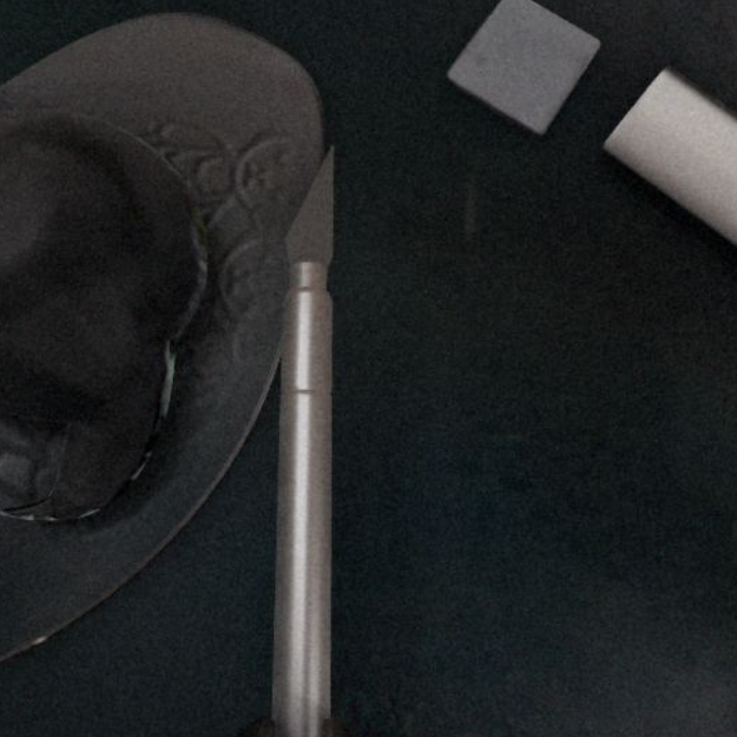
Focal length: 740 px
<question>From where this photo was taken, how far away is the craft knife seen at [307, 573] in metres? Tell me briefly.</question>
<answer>It's roughly 0.109 metres from the lens.</answer>
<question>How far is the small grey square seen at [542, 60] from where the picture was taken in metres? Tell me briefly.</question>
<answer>I'd estimate 0.198 metres.</answer>
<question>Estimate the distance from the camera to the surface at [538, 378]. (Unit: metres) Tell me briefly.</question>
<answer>Depth: 0.178 metres.</answer>
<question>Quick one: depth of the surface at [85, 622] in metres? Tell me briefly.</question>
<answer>The camera is 0.153 metres from the surface at [85, 622].</answer>
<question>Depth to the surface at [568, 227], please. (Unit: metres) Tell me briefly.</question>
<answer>It's about 0.189 metres away.</answer>
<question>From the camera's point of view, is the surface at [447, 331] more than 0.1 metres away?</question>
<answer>yes</answer>
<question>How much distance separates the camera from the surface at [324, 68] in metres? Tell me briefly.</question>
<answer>About 0.193 metres from the camera.</answer>
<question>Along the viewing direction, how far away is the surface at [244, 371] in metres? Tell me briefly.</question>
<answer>Its depth is about 0.167 metres.</answer>
